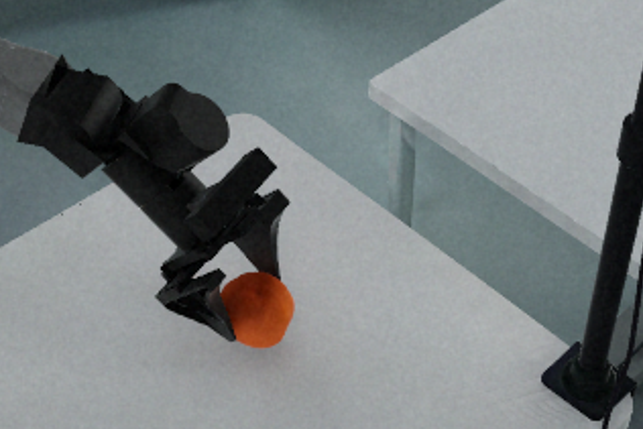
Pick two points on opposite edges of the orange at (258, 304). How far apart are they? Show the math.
Real size ≈ 7.6 cm
Opposite edges: (247, 272), (274, 345)
Size in pixels = sqrt((274 - 247)^2 + (345 - 272)^2) = 78 px
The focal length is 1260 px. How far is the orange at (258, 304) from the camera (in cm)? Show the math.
Distance = focal length * real size / size in pixels = 1260 * 7.6 / 78 = 122.8 cm
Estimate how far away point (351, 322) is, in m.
1.279
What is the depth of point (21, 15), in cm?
281.5
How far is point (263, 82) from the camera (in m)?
2.704
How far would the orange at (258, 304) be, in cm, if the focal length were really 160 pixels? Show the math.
Distance = focal length * real size / size in pixels = 160 * 7.6 / 78 = 15.6 cm
